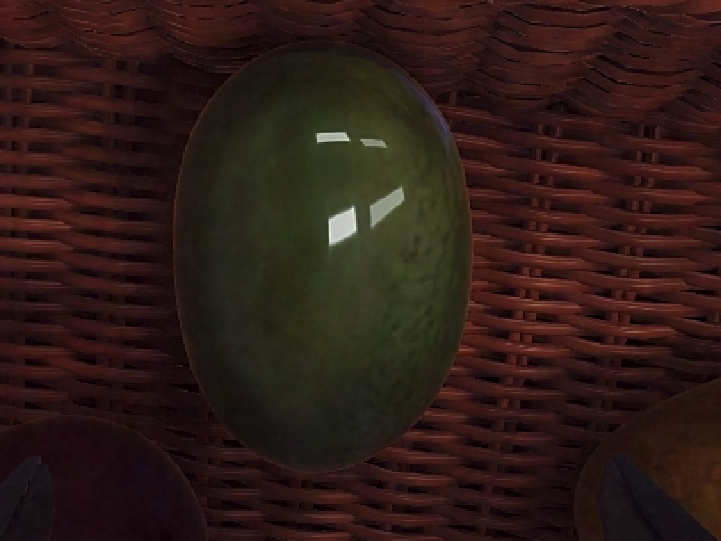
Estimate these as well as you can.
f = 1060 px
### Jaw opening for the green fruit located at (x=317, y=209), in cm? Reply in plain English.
Around 5.5 centimetres across.

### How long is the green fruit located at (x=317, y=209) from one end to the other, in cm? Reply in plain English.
8.0 centimetres end to end.

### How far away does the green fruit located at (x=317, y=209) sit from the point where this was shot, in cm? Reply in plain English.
It's roughly 17.7 centimetres from the lens.

